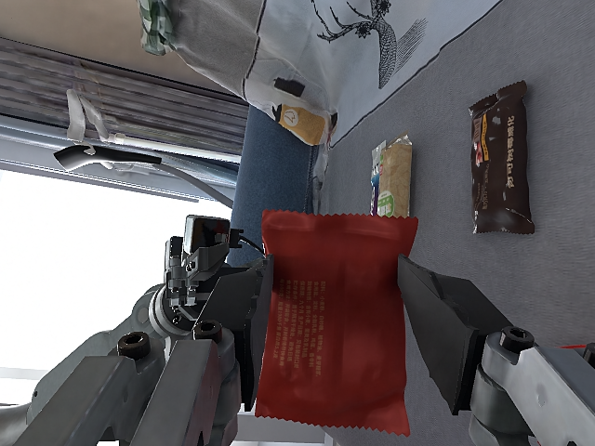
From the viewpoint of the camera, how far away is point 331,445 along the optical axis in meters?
1.324

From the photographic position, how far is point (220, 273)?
326 mm

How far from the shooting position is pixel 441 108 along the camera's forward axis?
0.389 m

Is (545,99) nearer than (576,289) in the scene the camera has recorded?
No

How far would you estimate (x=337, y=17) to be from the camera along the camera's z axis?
0.550m

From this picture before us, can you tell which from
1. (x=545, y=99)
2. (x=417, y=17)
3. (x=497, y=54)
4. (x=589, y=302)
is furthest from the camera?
(x=417, y=17)

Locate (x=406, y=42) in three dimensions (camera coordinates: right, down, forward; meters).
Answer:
(0.149, -0.247, 0.483)

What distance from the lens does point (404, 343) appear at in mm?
128

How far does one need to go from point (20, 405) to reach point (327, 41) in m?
0.746

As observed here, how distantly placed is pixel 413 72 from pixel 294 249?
16.23 inches

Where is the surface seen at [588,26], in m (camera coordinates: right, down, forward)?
(0.195, -0.132, 0.239)

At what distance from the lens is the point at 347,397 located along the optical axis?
127 mm

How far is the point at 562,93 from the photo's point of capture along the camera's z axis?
0.817 feet

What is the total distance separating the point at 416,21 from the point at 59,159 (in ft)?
3.106

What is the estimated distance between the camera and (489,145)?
11.21 inches

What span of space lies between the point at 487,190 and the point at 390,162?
0.517 feet

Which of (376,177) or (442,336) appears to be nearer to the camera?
(442,336)
